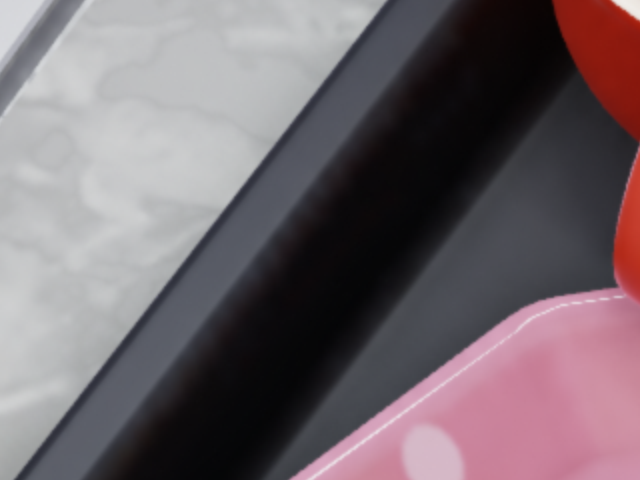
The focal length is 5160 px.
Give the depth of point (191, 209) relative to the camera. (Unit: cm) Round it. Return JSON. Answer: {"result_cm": 63}
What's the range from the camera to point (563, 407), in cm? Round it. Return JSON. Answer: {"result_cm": 60}
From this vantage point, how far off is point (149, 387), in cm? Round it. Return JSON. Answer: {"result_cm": 60}
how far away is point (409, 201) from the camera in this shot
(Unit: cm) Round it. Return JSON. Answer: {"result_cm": 62}
